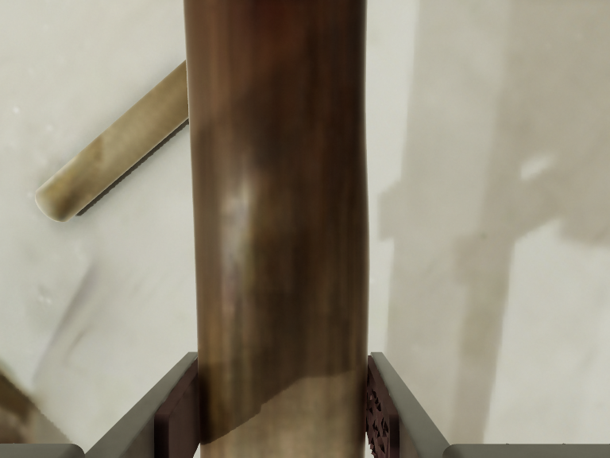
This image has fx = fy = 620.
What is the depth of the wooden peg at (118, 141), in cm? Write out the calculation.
Real span ~ 2.0 cm
Endpoints: (107, 128), (136, 162)
Span in the image = sqrt((136 - 107)**2 + (162 - 128)**2) = 45 px
Distance from the camera = focal length * real span / span in the image = 620 * 2.0 / 45 = 27.6 cm
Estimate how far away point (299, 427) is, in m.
0.152
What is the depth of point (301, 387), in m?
0.150
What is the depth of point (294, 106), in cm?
13.6
